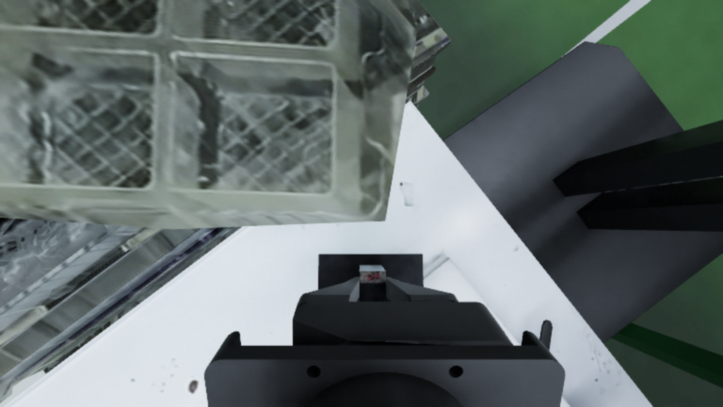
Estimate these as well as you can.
The surface at 134,68 lies at roughly 6 inches from the camera.
The surface at 169,73 appears at a camera distance of 6 inches.
Between the surface at 179,240 and the surface at 699,248, the object deeper in the scene is the surface at 699,248.
